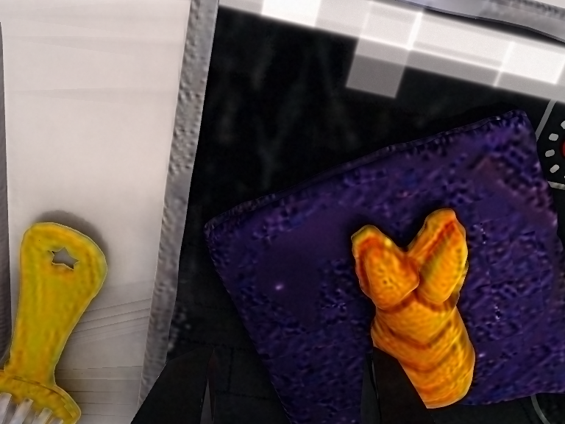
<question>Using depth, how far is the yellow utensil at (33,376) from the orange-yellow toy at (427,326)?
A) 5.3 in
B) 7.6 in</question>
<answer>A</answer>
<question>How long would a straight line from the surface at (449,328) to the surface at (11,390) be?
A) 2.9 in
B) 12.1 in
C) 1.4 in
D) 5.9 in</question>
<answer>D</answer>
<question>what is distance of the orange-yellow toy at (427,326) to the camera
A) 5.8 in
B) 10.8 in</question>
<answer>A</answer>
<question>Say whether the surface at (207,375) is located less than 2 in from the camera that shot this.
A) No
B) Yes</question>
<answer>A</answer>
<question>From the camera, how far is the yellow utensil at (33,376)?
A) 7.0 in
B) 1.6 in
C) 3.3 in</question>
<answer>A</answer>
